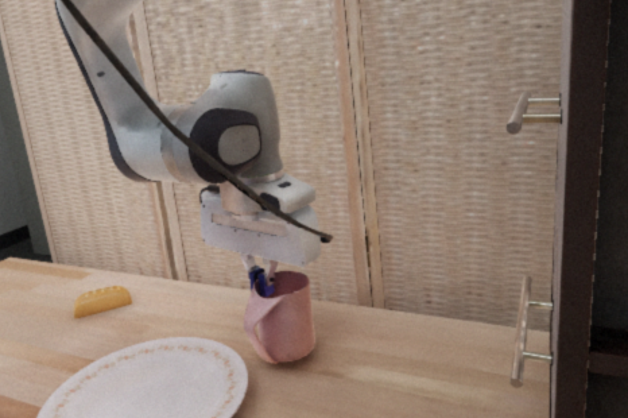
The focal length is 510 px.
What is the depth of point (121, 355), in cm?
73.4
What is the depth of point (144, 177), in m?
0.637
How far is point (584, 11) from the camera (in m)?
0.235
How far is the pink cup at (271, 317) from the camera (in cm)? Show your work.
Real size ≈ 9.7 cm
Edge pixels: (244, 320), (312, 313)
Apparent size = sqrt((312 - 244)^2 + (320 - 313)^2) = 68 px
Depth = focal length * real size / apparent size = 510 * 9.7 / 68 = 72.8 cm
